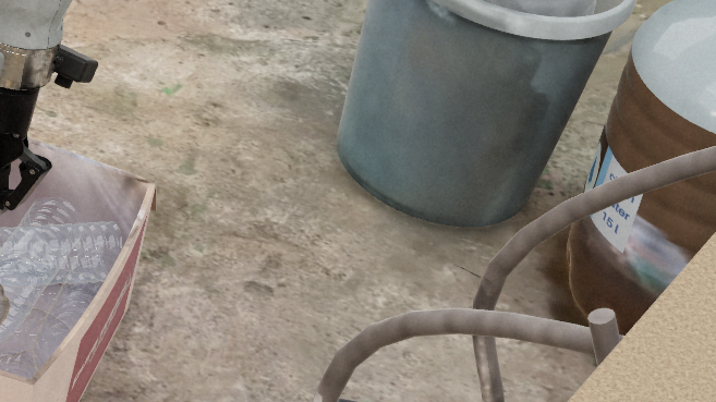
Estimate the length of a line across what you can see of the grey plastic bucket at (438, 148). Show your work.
True span: about 25.7 cm
Edge pixels: (357, 47), (579, 98)
Span in the image = sqrt((579 - 357)^2 + (98 - 47)^2) = 228 px
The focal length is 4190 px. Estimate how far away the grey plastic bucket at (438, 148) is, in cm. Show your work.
Depth = focal length * true span / span in the image = 4190 * 25.7 / 228 = 472.3 cm
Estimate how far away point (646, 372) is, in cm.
341.6
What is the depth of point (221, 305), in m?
4.563
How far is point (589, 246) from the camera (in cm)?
462.5
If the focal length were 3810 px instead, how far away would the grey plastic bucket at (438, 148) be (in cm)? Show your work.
Depth = focal length * true span / span in the image = 3810 * 25.7 / 228 = 429.5 cm
